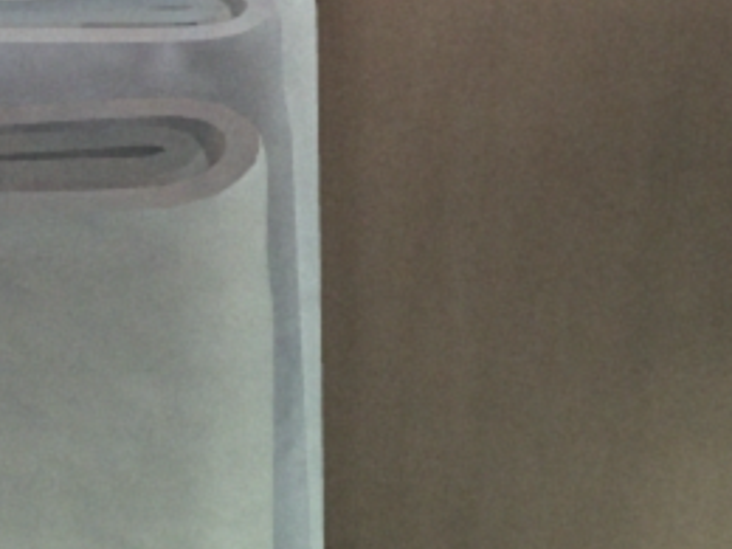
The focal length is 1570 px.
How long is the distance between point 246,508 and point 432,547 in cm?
15.2

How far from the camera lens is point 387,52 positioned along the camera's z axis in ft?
0.863

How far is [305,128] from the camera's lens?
0.764ft

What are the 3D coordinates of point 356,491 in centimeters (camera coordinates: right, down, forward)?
(-0.2, 4.3, 31.1)

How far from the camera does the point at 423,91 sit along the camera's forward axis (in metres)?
0.267

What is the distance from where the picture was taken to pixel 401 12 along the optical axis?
0.851ft

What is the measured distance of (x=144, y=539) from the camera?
0.169 meters

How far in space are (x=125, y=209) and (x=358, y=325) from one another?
0.152 metres

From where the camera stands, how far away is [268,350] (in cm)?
16.2

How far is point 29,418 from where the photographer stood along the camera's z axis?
0.512 feet

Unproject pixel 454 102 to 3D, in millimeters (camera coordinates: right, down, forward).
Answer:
(15, -29, 268)

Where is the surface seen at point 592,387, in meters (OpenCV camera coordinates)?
(0.042, 0.021, 0.299)

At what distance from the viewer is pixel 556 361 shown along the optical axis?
296 millimetres

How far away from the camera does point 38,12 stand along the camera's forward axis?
0.184 m
